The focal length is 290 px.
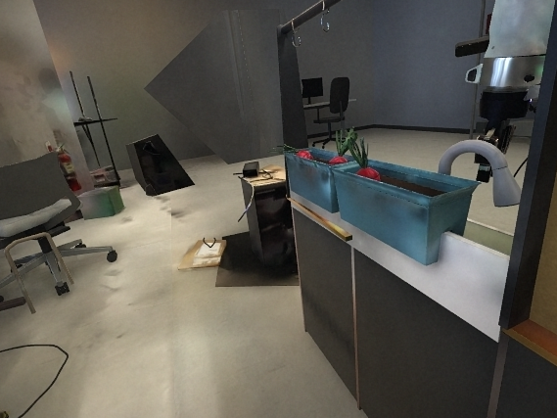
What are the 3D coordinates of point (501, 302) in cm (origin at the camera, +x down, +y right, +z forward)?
(12.1, 28.7, 38.4)

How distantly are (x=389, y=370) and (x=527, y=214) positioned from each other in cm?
50.3

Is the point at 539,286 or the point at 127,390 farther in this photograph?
the point at 127,390

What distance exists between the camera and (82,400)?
3.325 ft

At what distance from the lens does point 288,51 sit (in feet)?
2.776

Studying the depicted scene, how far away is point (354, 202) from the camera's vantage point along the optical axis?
582 mm

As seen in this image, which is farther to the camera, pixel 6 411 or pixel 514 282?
pixel 6 411

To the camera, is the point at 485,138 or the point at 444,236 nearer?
the point at 444,236

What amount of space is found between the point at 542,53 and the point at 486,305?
1.341 ft

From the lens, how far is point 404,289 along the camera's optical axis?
561 mm

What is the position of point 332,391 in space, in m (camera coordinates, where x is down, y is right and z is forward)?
(0.574, 0.169, 0.945)

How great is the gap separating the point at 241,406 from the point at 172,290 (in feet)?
2.616

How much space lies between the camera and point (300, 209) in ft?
3.060

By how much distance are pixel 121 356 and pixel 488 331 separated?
1259 millimetres

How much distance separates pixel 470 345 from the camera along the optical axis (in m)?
0.451

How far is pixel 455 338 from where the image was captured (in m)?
0.475

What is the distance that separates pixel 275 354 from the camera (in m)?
1.101
